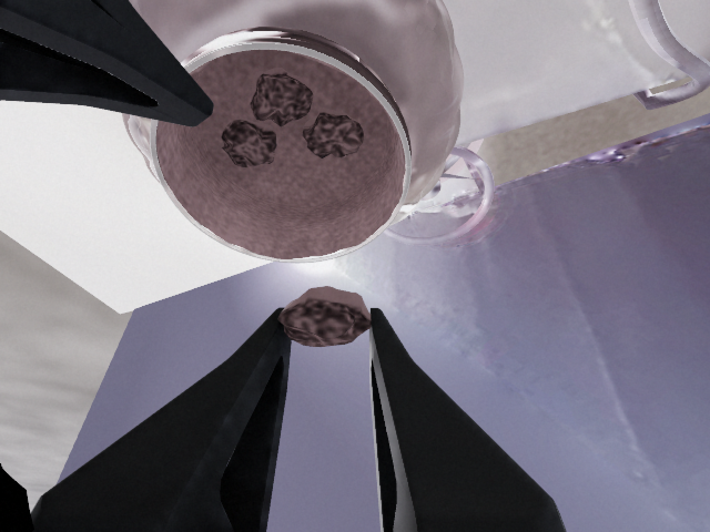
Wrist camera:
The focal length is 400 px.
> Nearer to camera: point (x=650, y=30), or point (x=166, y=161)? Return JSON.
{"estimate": "point (x=166, y=161)"}
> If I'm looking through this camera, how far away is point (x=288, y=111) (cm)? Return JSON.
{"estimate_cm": 16.5}
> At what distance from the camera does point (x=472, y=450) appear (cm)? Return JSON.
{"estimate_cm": 6.2}
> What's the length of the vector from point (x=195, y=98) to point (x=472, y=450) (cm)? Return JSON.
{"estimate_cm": 12.2}
